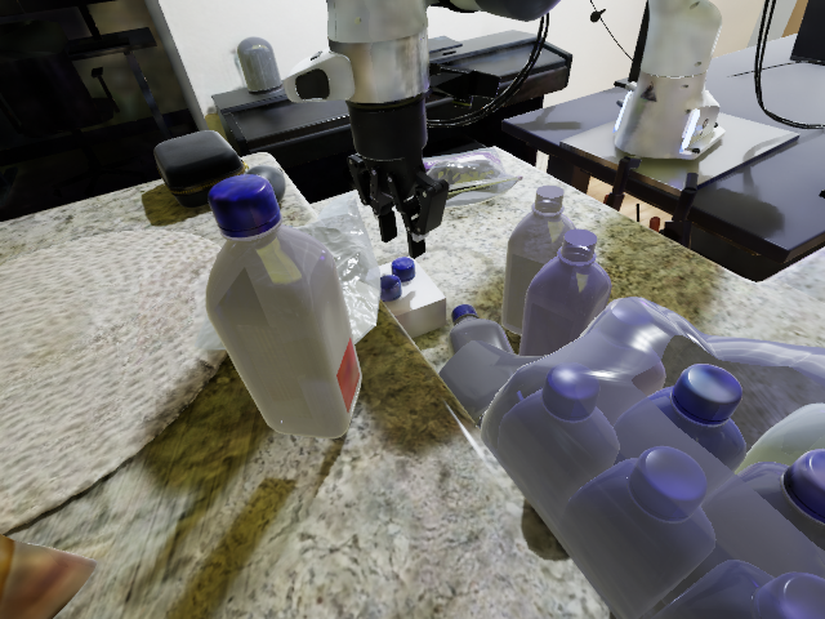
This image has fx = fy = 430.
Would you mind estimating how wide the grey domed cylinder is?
12.4cm
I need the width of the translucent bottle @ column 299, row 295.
7.7cm
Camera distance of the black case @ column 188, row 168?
54.5cm
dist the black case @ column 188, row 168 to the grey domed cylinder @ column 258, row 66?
119.3cm
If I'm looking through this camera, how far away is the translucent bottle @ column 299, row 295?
22.1cm
